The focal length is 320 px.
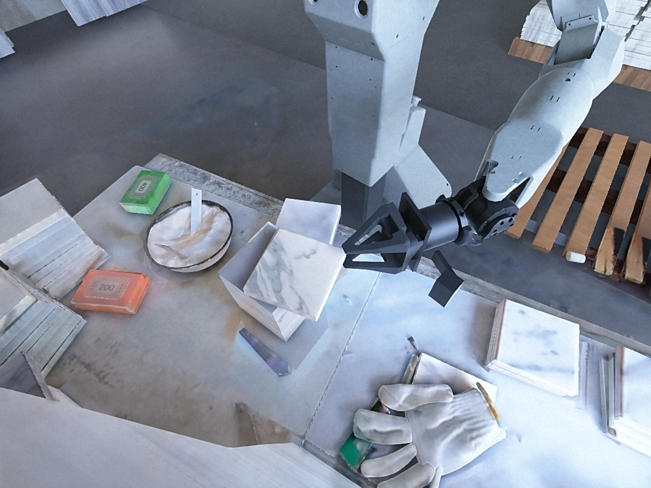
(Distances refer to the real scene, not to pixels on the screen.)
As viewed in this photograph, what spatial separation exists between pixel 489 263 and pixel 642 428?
116.9 centimetres

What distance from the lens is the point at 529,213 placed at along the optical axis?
149.0cm

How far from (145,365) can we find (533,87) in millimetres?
768

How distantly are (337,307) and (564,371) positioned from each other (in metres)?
0.316

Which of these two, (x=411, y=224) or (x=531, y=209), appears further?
(x=531, y=209)

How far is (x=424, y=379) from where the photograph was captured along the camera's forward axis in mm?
436

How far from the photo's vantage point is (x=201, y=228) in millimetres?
576

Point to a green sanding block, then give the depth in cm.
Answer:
(152,194), 63.0 cm

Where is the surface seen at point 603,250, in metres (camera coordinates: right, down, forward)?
(1.191, 0.029, 1.358)

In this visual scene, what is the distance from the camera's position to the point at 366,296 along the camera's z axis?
20.40 inches

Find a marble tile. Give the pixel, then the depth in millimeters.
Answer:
(304, 269), 405 millimeters

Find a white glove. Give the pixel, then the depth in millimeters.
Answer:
[443,445], 380 millimeters

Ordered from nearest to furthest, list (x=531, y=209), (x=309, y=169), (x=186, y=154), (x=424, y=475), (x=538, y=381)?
(x=424, y=475)
(x=538, y=381)
(x=531, y=209)
(x=309, y=169)
(x=186, y=154)

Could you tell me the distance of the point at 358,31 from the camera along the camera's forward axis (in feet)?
2.034

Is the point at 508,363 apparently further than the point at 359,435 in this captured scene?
Yes

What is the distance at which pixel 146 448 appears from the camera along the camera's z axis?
0.088 metres

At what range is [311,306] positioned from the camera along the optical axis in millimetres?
375

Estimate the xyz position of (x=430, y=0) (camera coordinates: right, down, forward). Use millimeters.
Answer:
(226, -526, 684)

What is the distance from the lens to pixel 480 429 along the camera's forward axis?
15.10 inches

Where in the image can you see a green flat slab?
[355,459]

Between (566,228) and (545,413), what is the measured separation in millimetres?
1497
